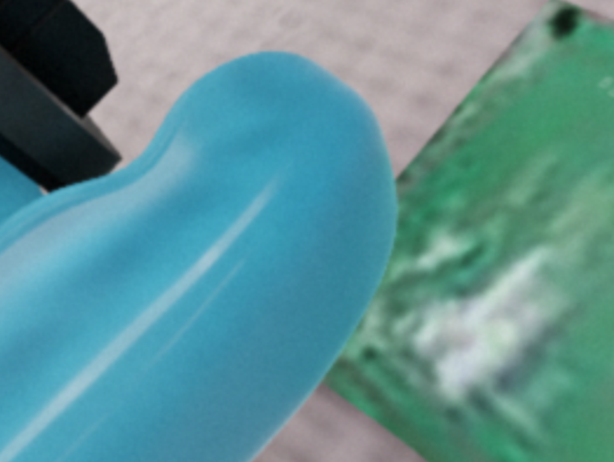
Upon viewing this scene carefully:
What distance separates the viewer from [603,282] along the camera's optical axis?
0.379 feet

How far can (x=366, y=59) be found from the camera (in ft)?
0.55

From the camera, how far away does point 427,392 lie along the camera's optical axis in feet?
0.41

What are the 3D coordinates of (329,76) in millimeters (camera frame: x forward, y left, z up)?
(57, -2, 12)

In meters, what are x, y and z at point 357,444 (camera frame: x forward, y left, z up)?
(0.129, -0.008, -0.037)

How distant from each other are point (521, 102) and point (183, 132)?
0.339ft

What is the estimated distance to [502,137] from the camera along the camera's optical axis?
0.14 metres

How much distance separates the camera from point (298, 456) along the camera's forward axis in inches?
5.25

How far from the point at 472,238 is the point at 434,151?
22 mm

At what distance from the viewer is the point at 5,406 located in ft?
0.14

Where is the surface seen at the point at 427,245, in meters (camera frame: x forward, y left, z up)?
(0.136, -0.021, -0.002)

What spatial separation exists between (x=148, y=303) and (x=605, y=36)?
12.4cm

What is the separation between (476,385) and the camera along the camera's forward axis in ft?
0.39

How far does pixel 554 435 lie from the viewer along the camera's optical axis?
0.364 feet

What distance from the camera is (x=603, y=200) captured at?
12.2cm
